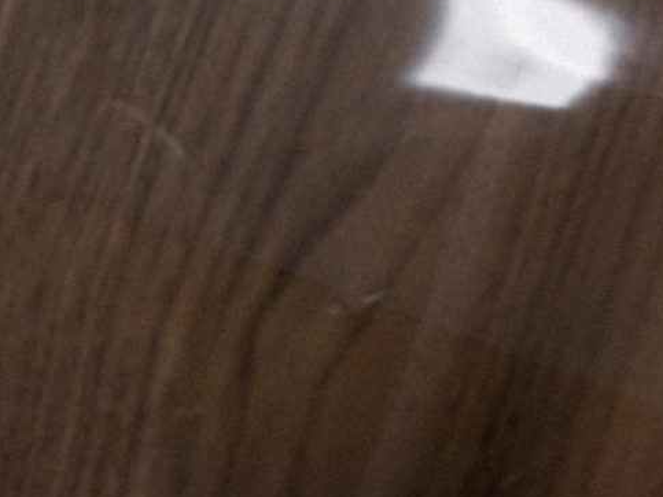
Is the spot at pixel 37,486 more distant from the camera than 20 in?

no

What is the depth value of the spot at pixel 249,321 (inches)? Round it.

8 in

Depth reading at the spot at pixel 413,444 (inches)? Round it.

8 in

dist the spot at pixel 37,486 to the spot at pixel 413,444 (inches)? Round it.

3 in

